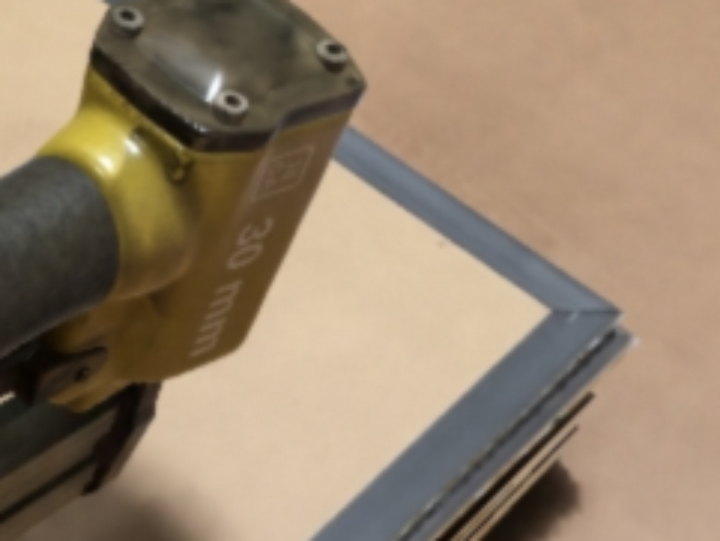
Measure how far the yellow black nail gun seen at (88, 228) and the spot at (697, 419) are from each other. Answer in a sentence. A string stretched from the yellow black nail gun seen at (88, 228) to the spot at (697, 419) would measure 423 millimetres.
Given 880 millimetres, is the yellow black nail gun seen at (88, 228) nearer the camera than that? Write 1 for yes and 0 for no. 1
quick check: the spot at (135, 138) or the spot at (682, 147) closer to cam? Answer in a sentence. In the depth comparison of the spot at (135, 138) and the spot at (682, 147), the closer one is the spot at (135, 138).
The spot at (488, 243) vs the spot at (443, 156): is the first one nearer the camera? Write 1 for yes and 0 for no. 1
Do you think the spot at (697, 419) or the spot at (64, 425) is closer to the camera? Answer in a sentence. Of the spot at (697, 419) and the spot at (64, 425), nearest the camera position is the spot at (64, 425).
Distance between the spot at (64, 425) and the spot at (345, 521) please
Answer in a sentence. From the spot at (64, 425) to the spot at (345, 521) it is 133 millimetres.
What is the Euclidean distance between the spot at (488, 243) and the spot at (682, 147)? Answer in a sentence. As the crow flies, the spot at (488, 243) to the spot at (682, 147) is 226 millimetres.
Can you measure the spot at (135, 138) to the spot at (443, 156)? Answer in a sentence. The spot at (135, 138) and the spot at (443, 156) are 444 millimetres apart.
